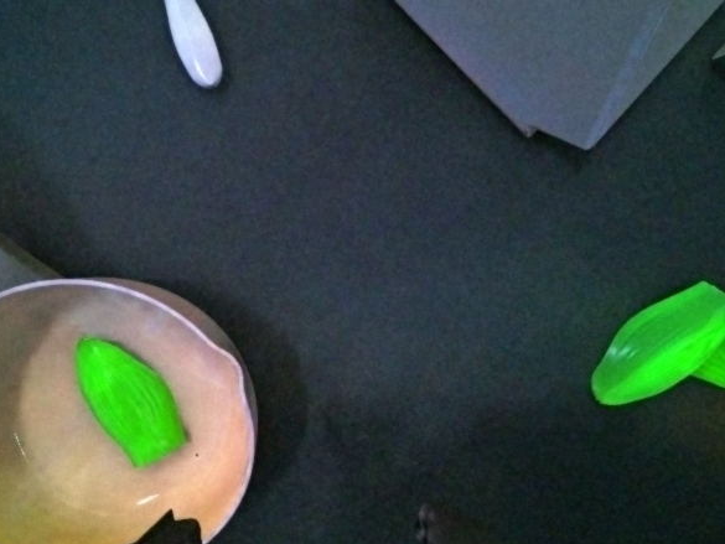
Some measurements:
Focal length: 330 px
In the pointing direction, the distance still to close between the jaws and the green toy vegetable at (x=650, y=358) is 6.3 centimetres.
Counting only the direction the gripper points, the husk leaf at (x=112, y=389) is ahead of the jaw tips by 5.3 centimetres.
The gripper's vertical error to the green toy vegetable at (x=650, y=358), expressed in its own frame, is 1.9 centimetres up.
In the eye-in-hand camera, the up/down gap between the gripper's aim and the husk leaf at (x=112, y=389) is 1.0 centimetres up.
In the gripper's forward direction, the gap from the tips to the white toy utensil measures 6.2 centimetres.
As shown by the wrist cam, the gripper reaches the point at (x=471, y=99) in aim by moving up.
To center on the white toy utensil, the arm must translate left.
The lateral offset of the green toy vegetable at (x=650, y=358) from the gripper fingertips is 14.3 centimetres right.
